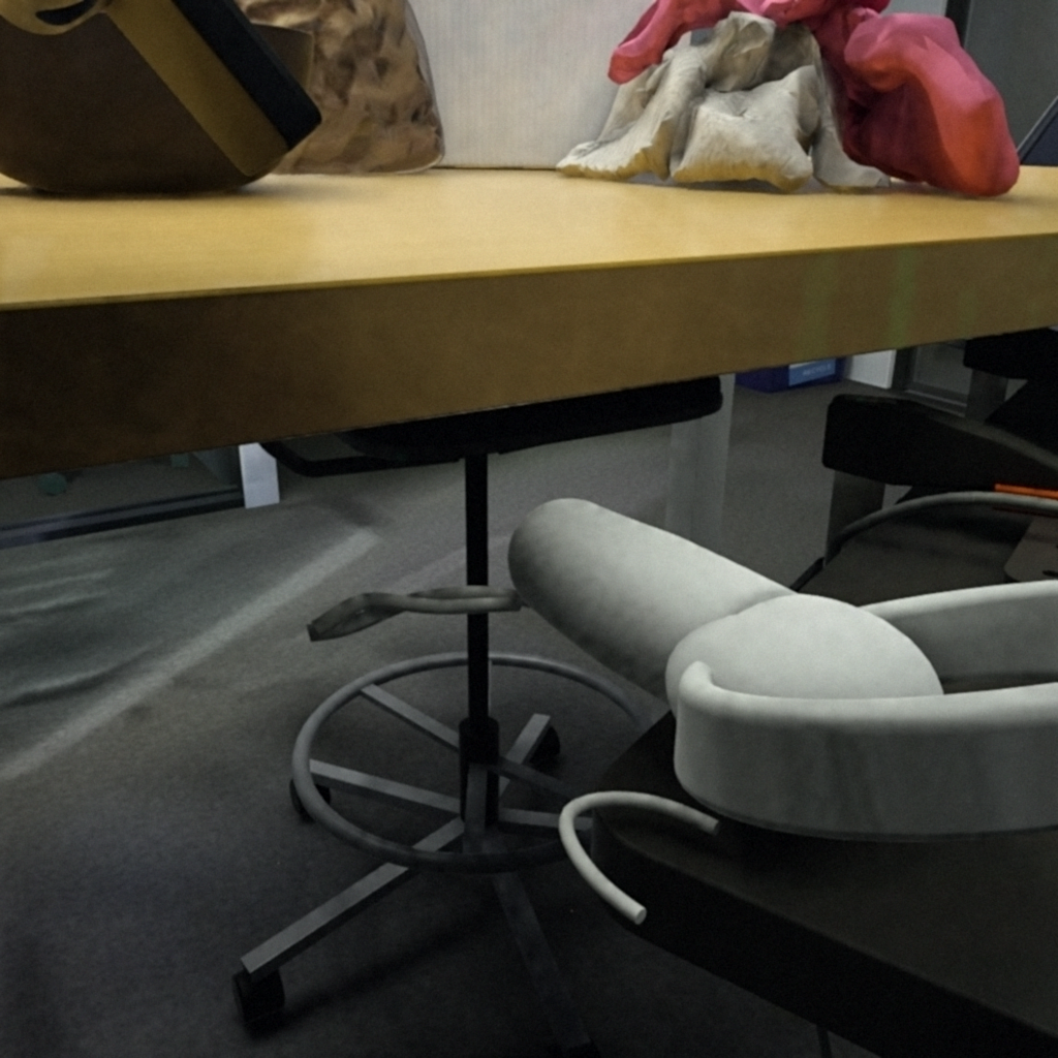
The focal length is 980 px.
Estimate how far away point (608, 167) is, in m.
0.608
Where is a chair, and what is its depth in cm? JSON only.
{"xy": [478, 745], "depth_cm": 129.5}
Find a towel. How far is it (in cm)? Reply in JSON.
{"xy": [767, 110], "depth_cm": 51.9}
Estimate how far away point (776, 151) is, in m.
0.507
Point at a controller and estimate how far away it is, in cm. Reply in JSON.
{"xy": [837, 708], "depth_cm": 13.2}
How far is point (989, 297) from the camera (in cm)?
32.5
